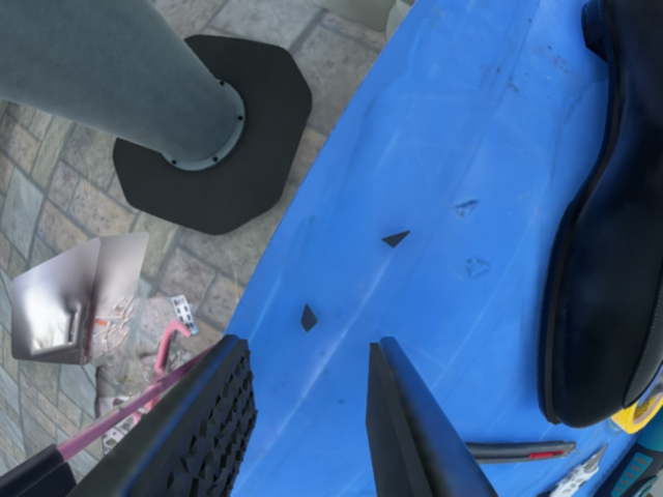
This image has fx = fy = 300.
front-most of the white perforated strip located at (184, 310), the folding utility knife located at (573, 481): the folding utility knife
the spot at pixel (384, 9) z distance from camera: 19.3 inches
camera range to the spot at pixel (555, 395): 4.3 inches
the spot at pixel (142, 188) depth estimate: 23.2 inches
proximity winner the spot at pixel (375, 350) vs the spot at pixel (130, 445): the spot at pixel (130, 445)
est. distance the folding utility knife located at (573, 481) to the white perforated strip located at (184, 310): 29.2 inches
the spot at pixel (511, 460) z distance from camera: 5.1 inches
